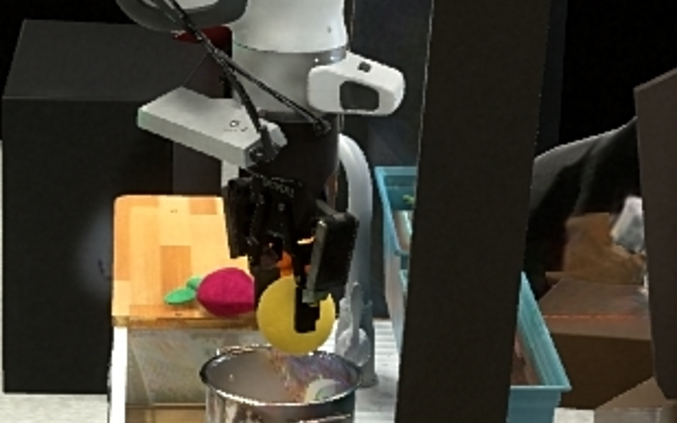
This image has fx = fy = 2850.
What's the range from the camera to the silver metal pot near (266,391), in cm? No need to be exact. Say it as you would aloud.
Two hundred thirty-one centimetres

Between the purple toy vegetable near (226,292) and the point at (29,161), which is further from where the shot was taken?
The point at (29,161)

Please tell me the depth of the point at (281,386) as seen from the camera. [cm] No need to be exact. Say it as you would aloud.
Two hundred thirty-one centimetres

